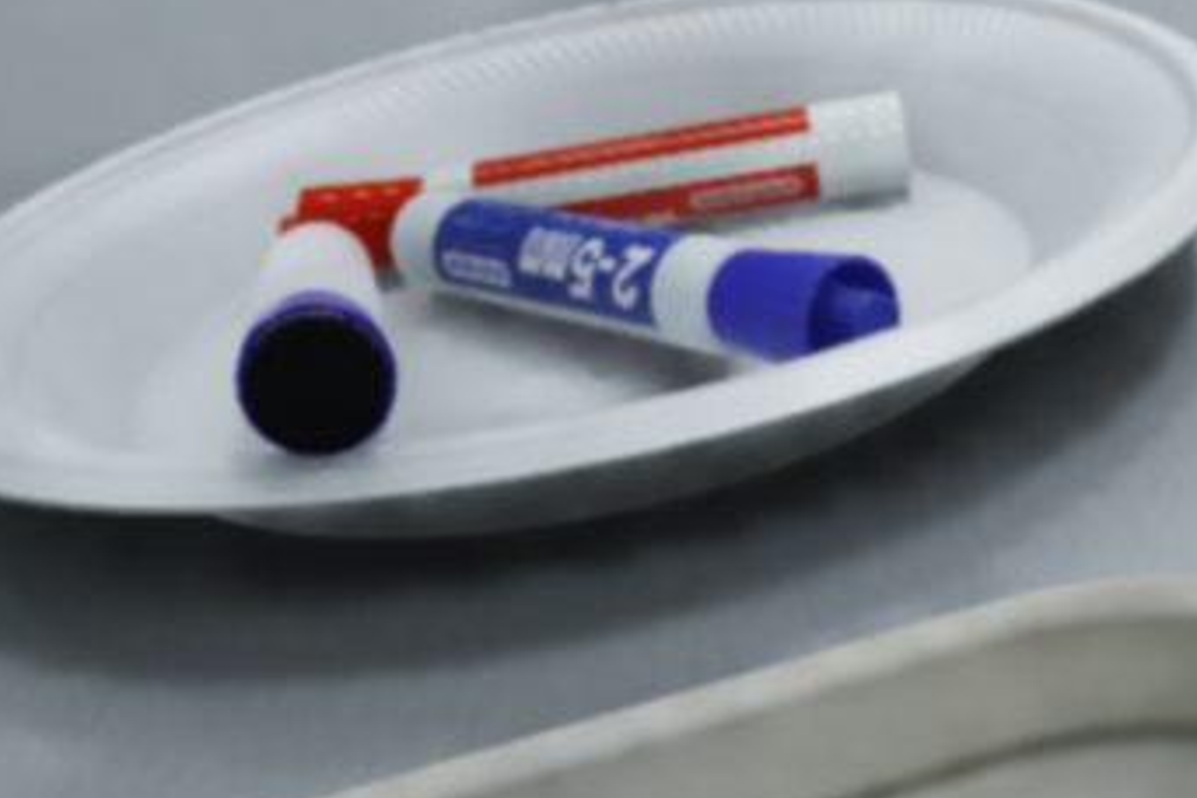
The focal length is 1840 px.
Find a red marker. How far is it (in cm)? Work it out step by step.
Position in the image: (603, 169)
Edges: (658, 133), (673, 223)
Size in pixels = sqrt((673 - 658)^2 + (223 - 133)^2) = 91 px
Physical size ≈ 1.7 cm
Distance from the camera = focal length * physical size / size in pixels = 1840 * 1.7 / 91 = 34.4 cm
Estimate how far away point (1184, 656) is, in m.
0.12
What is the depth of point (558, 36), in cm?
40.3
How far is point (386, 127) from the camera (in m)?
0.39
